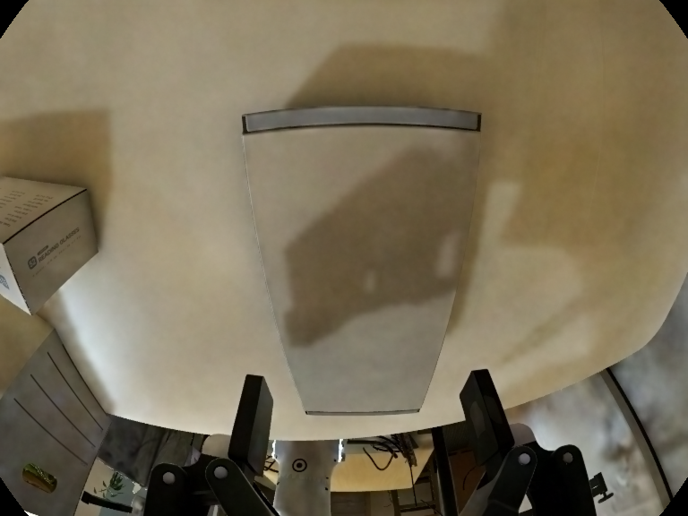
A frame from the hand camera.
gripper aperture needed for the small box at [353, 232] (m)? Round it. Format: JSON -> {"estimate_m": 0.08}
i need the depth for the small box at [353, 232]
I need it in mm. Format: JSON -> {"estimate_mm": 95}
